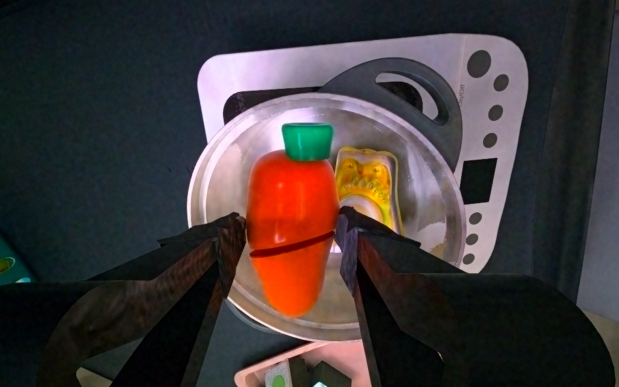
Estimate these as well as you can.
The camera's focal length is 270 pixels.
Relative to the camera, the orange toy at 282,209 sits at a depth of 9.2 centimetres.
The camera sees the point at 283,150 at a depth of 10.1 centimetres.
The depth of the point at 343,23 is 16.6 centimetres.
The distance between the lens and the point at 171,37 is 18.7 centimetres.
